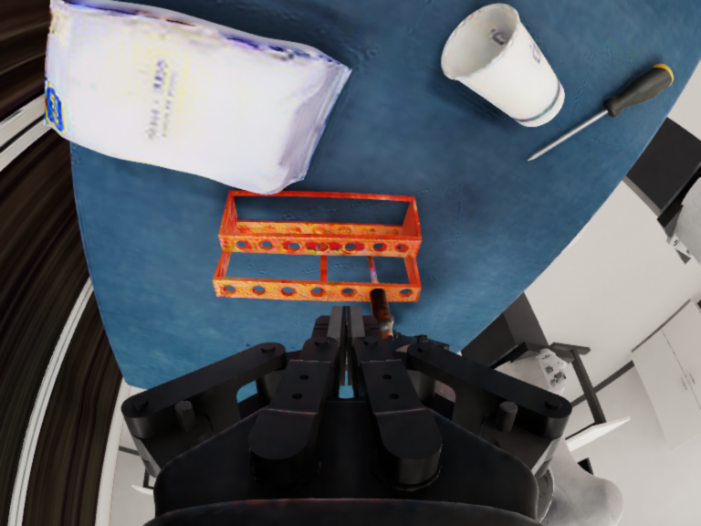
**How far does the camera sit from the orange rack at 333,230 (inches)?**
about 13.6 inches

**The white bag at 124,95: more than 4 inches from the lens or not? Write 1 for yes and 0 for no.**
1

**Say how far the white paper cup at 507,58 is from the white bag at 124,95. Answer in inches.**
about 10.0 inches

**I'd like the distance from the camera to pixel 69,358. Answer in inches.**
about 26.0 inches

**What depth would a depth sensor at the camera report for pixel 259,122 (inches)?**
about 8.2 inches

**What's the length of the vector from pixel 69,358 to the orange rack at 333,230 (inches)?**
about 33.9 inches

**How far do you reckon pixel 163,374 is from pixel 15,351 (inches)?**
about 11.9 inches

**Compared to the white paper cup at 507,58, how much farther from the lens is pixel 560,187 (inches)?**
about 6.1 inches

